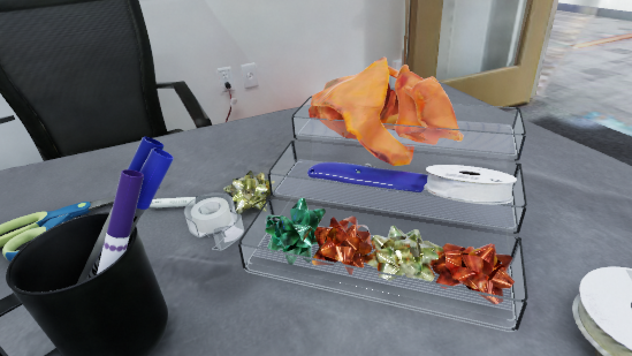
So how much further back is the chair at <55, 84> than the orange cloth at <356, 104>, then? 728 mm.
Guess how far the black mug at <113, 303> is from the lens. 261 mm.
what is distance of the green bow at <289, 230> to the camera 372 mm.
